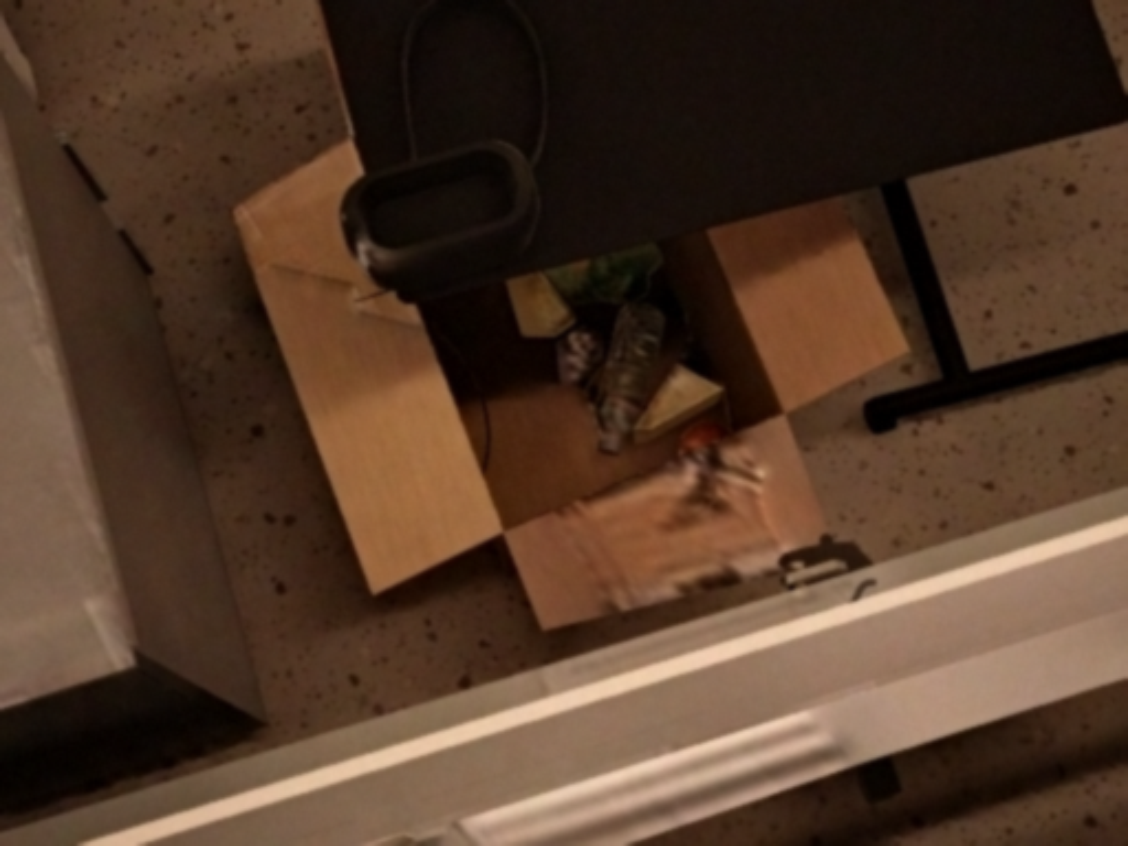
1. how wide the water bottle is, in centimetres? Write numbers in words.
six centimetres
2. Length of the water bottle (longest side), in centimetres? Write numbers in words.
twenty centimetres
